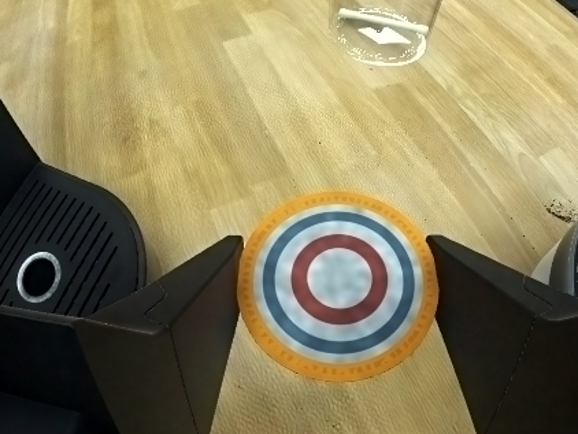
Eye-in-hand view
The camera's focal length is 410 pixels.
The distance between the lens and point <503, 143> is 24.9 cm.
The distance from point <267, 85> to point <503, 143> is 17.0 cm.
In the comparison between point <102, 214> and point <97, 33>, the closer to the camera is point <102, 214>.
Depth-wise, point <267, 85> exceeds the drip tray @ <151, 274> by 9.4 cm.
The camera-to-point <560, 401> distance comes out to 5.0 cm.
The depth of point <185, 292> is 7.2 cm.
